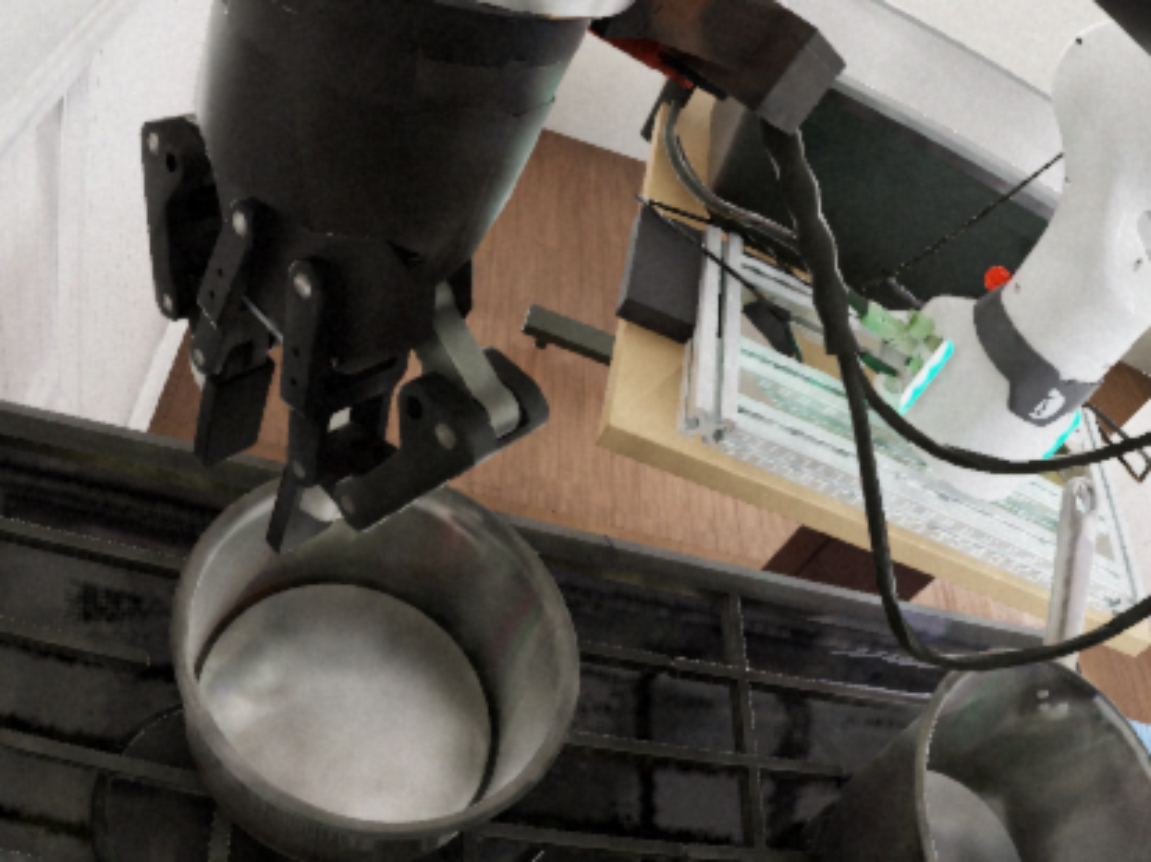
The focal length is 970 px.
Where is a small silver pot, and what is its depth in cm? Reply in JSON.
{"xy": [370, 652], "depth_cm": 43.1}
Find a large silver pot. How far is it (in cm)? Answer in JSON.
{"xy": [1010, 852], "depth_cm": 48.0}
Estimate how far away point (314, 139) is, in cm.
16.7
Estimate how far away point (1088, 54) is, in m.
0.548
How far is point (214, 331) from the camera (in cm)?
25.0
